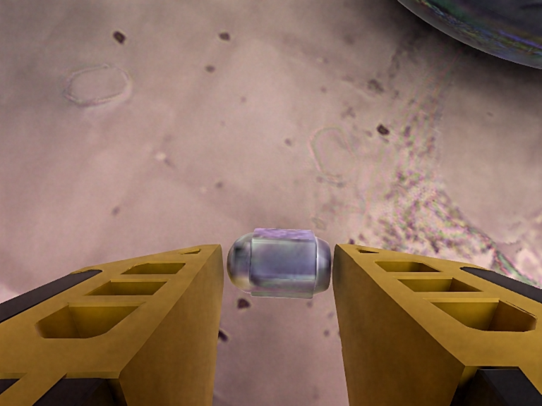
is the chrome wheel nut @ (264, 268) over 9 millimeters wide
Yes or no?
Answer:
yes
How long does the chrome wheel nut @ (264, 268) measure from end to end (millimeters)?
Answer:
29
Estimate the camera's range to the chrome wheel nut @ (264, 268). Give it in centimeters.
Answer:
7.9
